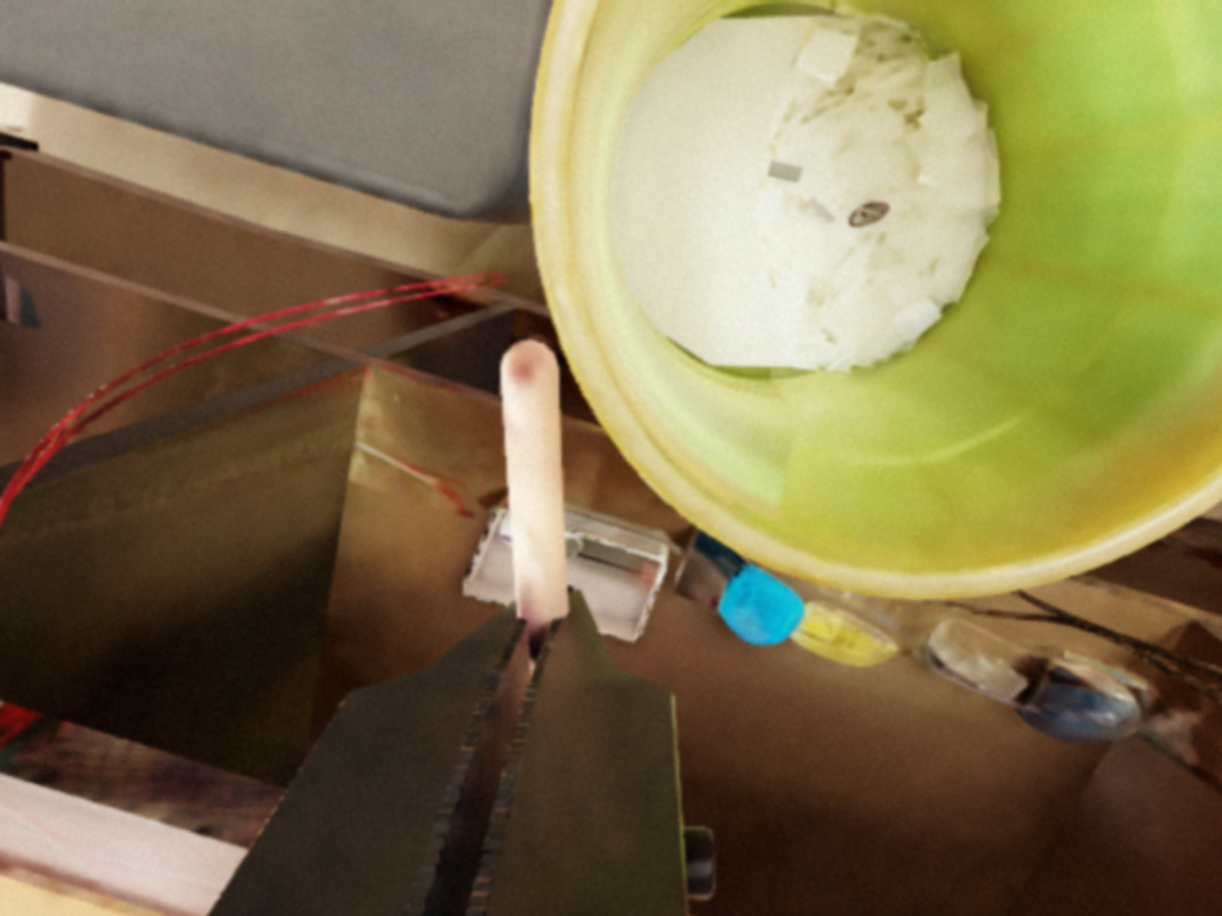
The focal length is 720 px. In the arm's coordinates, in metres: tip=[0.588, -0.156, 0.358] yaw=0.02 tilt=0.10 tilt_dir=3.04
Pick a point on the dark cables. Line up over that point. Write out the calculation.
Dark cables: pixel (1054, 619)
Going straight down, the gripper lands at: (688, 316)
Offset right in the picture ≈ 0.210 m
Offset up in the picture ≈ -0.147 m
Picture right, in the arm's axes = (cos(yaw), sin(yaw)) = (cos(0.02), sin(0.02)) = (1.000, 0.020)
Picture up, in the arm's axes = (-sin(yaw), cos(yaw)) = (-0.020, 1.000)
Move = offset right · picture right + offset up · picture up = 0.210 · (1.000, 0.020) + (-0.147) · (-0.020, 1.000) = (0.213, -0.143) m
Target = tip + move = (0.588, -0.156) + (0.213, -0.143) = (0.801, -0.299) m
Distance to move = √(0.213² + (-0.143)²) = 0.257 m
Lined up before moving (within 0.02 m)? 0.257 ≥ 0.02, so no
